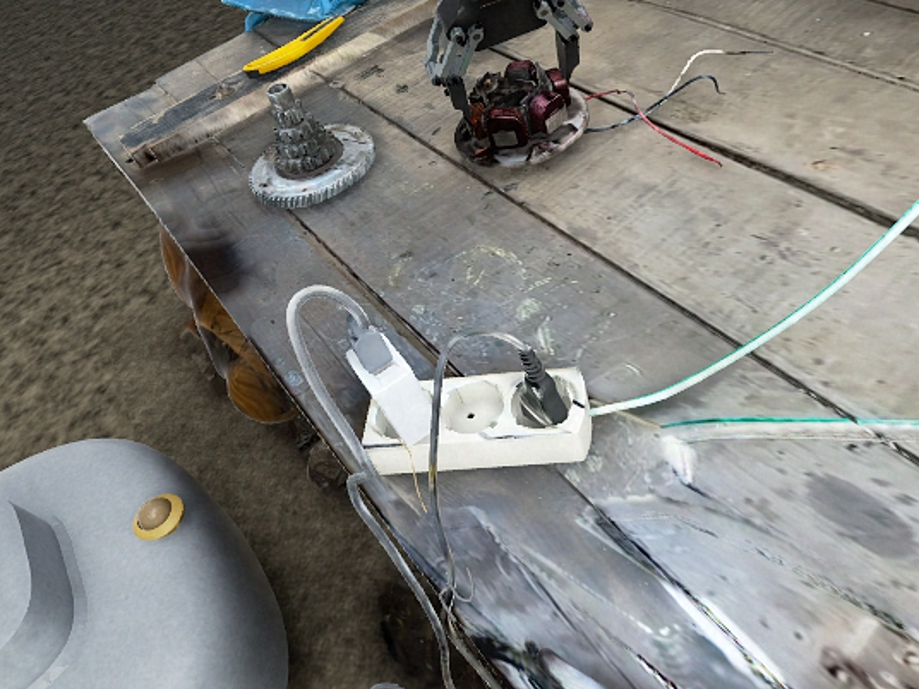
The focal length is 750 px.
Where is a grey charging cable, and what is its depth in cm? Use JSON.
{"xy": [390, 547], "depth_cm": 46.7}
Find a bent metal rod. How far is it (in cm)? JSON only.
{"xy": [578, 684], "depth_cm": 33.2}
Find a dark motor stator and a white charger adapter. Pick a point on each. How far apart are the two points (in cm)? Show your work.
Dark motor stator: at (515, 110), depth ≈ 60.2 cm
White charger adapter: at (393, 391), depth ≈ 39.7 cm
Offset in the image plane ≈ 23.0 cm
Depth offset = 60.2 − 39.7 = 20.5 cm
Total distance = √(offset in the image plane² + depth offset²) = √(23.0² + 20.5²) = 30.8 cm
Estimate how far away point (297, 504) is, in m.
1.18
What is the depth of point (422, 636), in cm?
100.3
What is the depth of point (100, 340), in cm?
160.0
